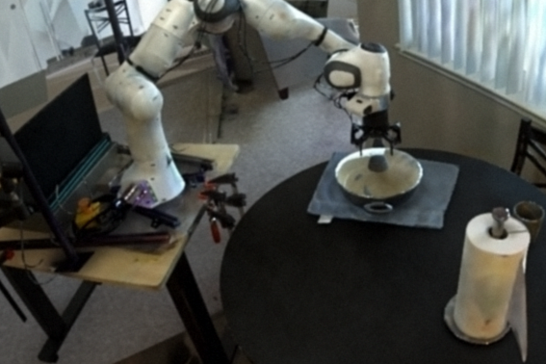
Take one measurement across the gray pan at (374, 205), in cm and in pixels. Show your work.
Physical size ≈ 19.6 cm
Edge pixels: (346, 199), (411, 197)
Size in the image = √((411 - 346)² + (199 - 197)²) = 65 px
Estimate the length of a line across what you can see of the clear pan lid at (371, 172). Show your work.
Physical size ≈ 26.7 cm
Edge pixels: (335, 172), (421, 172)
Size in the image = 421 - 335 = 86 px
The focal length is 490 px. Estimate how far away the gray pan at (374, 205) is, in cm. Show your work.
Depth = focal length × physical size / size in the image = 490 × 19.6 / 65 = 147.8 cm
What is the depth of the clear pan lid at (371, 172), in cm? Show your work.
Depth = focal length × physical size / size in the image = 490 × 26.7 / 86 = 152.1 cm
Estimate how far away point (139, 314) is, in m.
2.23
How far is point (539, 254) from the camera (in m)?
1.25
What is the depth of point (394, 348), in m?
1.09
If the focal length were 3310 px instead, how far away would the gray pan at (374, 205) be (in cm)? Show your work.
Depth = focal length × physical size / size in the image = 3310 × 19.6 / 65 = 998.1 cm
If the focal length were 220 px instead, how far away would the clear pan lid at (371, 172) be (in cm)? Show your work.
Depth = focal length × physical size / size in the image = 220 × 26.7 / 86 = 68.3 cm
